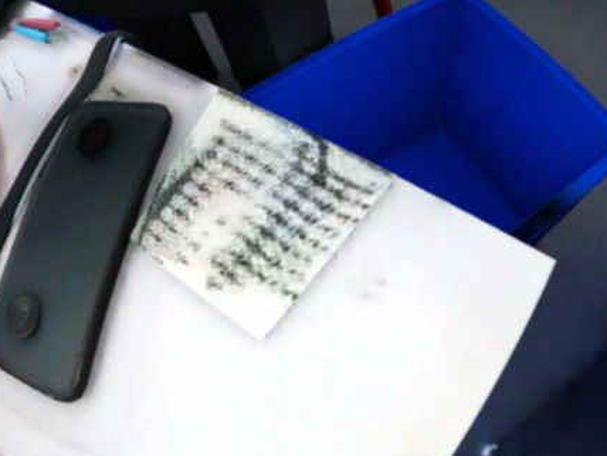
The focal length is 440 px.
Compared with the point at <177, 34>, is the dark rounded slab at <71, 195> closer to the camera?
A. Yes
B. No
A. Yes
Compared with the point at <458, 277>, is the point at <131, 235> closer to the camera?
A. No
B. Yes
A. No
Compared with the point at <104, 281>, is the point at <436, 98> closer to the camera?
A. No
B. Yes
A. No
